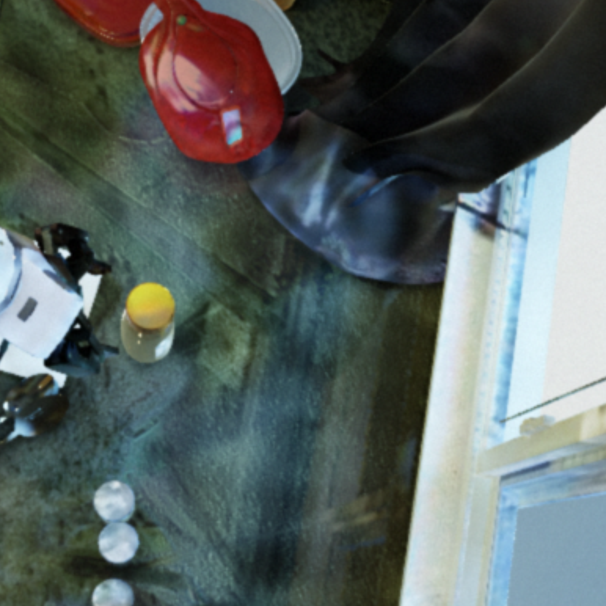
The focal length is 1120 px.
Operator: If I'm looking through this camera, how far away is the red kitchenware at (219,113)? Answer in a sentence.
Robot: The camera depth at the red kitchenware at (219,113) is 4.5 ft.
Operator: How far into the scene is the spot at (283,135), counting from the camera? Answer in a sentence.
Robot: The spot at (283,135) lies at roughly 4.8 ft from the camera.
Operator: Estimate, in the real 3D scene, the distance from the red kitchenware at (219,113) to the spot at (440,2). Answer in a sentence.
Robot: The Euclidean distance from the red kitchenware at (219,113) to the spot at (440,2) measures 1.0 ft.
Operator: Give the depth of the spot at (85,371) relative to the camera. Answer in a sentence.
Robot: The distance between the camera and the spot at (85,371) comes out to 3.6 ft.
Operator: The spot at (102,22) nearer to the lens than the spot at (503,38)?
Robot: No
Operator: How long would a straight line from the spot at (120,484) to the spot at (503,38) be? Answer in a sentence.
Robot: Taking depth into account, the spot at (120,484) and the spot at (503,38) are 2.1 ft apart.
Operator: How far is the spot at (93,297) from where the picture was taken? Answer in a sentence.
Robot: The z-distance from the camera to the spot at (93,297) is 4.5 ft.
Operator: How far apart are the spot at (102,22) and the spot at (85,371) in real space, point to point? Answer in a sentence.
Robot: A straight line from the spot at (102,22) to the spot at (85,371) would be 1.8 ft long.
